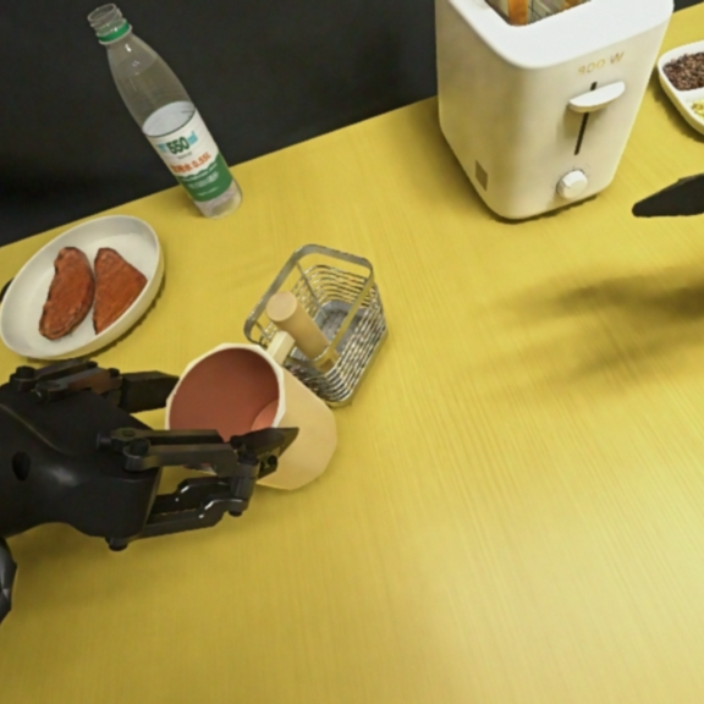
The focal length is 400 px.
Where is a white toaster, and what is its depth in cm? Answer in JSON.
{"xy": [516, 102], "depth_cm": 32.1}
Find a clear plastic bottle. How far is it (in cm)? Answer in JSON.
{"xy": [170, 113], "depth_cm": 41.5}
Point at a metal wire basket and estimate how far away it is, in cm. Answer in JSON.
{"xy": [346, 384], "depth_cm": 33.5}
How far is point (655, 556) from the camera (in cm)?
27.0
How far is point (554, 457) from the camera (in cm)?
31.3
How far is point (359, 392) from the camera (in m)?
0.37
